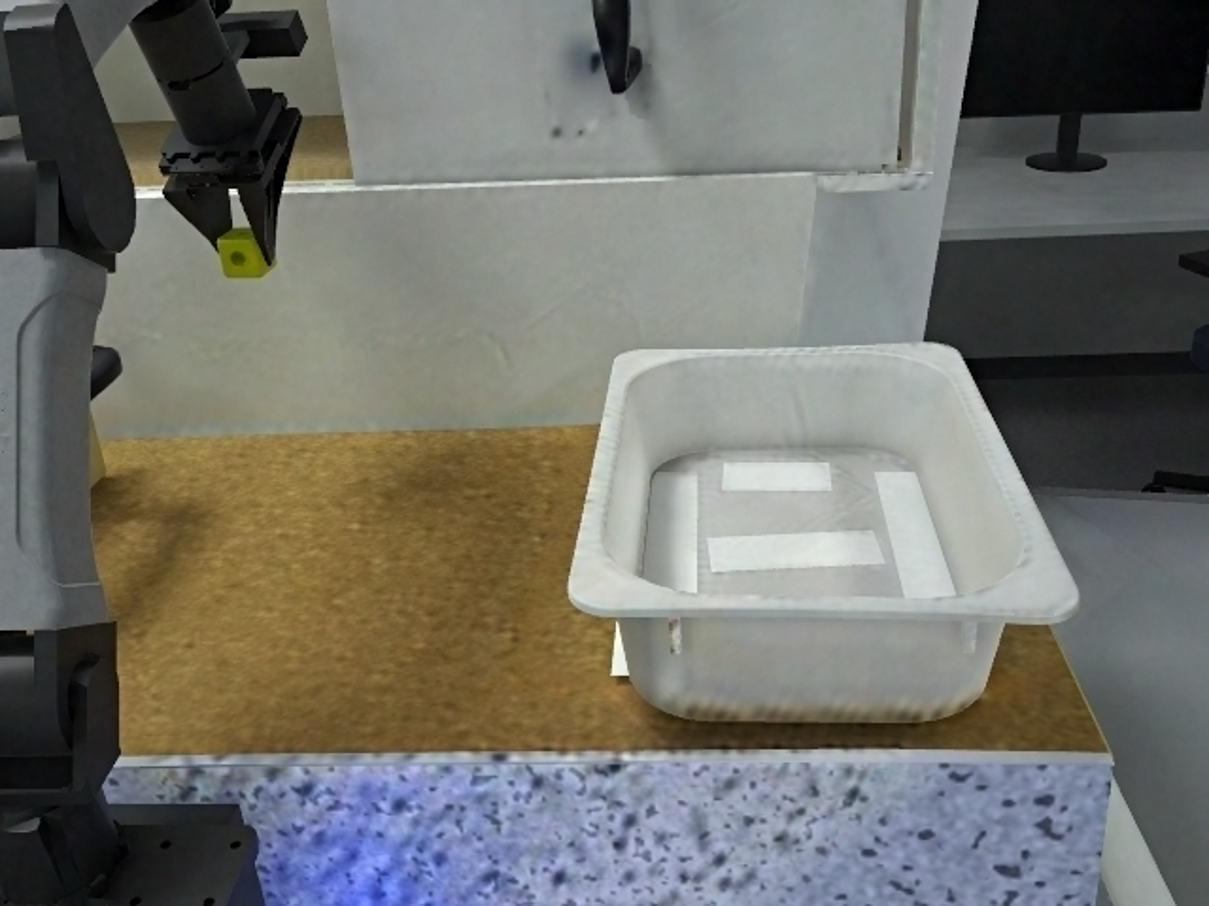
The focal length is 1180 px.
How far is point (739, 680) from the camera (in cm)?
71.7
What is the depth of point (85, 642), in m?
0.609
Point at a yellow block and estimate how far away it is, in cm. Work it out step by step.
Position in the image: (235, 248)
Endpoints: (224, 234), (259, 277)
Span in the image = √((259 - 224)² + (277 - 234)²) = 55 px
Physical span ≈ 4.3 cm
Depth = focal length · physical span / span in the image = 1180 · 4.3 / 55 = 92.3 cm
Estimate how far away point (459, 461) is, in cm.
109.4
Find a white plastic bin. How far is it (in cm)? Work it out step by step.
Position in the image: (866, 599)
Endpoints: (576, 541), (1048, 528)
Span in the image = √((1048 - 576)² + (541 - 528)²) = 472 px
Physical span ≈ 29.6 cm
Depth = focal length · physical span / span in the image = 1180 · 29.6 / 472 = 74.0 cm
